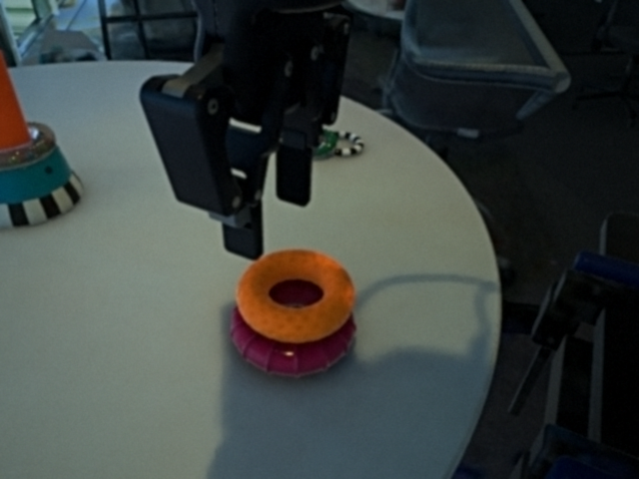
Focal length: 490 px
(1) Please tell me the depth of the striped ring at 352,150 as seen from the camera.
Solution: about 24.0 in
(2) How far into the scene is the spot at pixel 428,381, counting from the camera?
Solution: about 13.8 in
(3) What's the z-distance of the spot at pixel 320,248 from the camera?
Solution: about 18.3 in
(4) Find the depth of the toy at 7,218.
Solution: about 18.2 in
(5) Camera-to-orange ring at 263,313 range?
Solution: about 13.2 in
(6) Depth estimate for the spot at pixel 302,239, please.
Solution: about 18.7 in
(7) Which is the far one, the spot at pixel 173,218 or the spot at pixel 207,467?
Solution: the spot at pixel 173,218
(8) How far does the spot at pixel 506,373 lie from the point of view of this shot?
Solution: about 60.5 in
